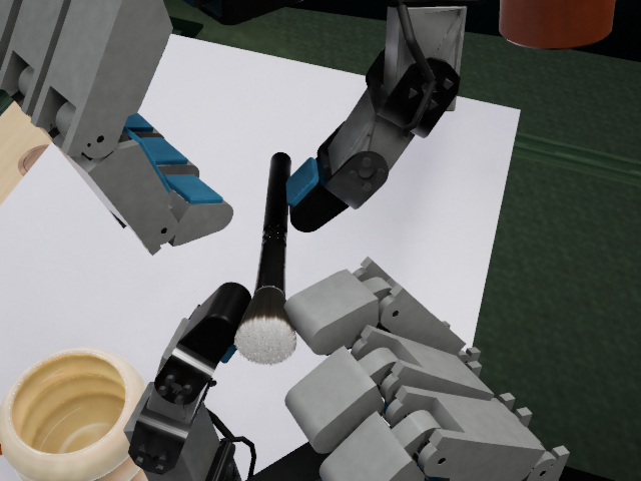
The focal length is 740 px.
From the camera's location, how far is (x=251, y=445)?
0.383 m

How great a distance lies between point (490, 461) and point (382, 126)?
134 mm

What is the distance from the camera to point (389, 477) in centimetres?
24.2

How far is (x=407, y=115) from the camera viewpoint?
0.955ft

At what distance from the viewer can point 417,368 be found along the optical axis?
0.270 metres

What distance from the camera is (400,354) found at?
11.27 inches

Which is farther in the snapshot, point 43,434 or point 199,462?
point 43,434

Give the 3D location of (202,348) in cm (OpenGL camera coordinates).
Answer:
(-4.8, -4.4, -30.3)

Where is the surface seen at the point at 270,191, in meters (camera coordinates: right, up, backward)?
(-0.025, 0.024, -0.372)

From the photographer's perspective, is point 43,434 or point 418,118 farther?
point 43,434

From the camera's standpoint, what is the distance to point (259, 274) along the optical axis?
32.0 cm

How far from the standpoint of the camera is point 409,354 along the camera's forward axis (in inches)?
11.14

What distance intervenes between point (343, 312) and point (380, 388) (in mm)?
32

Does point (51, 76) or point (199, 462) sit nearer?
point (51, 76)

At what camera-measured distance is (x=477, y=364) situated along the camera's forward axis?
324 millimetres

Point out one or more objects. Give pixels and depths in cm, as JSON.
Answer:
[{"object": "black makeup brush", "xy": [272, 337], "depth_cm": 28.8}]

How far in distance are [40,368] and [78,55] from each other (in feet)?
1.228

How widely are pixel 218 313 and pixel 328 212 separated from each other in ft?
0.220
